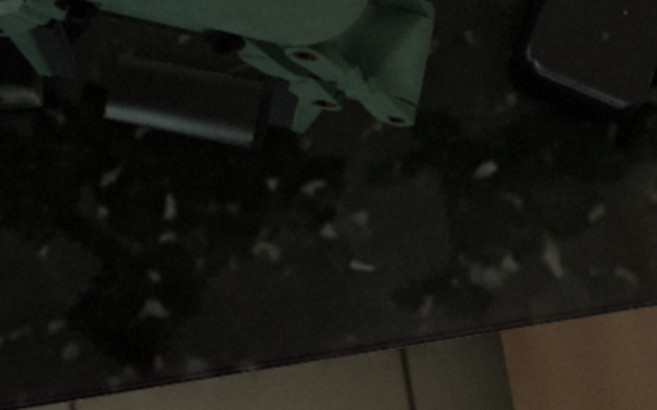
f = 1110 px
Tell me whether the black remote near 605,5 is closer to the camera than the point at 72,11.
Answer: no
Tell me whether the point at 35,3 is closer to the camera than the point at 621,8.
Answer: yes
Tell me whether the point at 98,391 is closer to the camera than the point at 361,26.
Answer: no
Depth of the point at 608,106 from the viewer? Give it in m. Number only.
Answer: 0.399
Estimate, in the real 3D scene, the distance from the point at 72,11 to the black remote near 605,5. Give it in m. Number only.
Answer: 0.219
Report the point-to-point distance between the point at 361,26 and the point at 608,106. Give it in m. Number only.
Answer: 0.138
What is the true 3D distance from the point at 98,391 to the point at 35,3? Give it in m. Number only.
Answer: 0.157
